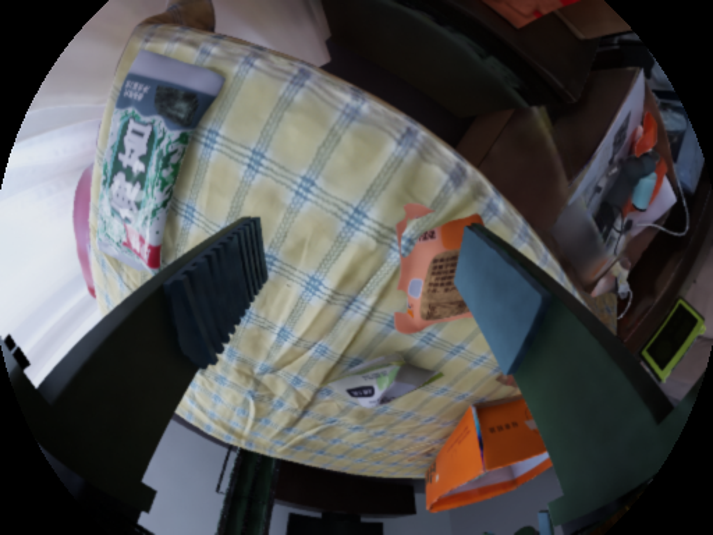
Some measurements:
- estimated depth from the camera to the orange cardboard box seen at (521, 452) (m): 0.15
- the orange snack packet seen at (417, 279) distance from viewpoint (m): 0.14
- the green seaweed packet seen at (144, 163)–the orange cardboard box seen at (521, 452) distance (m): 0.36
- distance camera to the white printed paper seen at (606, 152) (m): 0.21
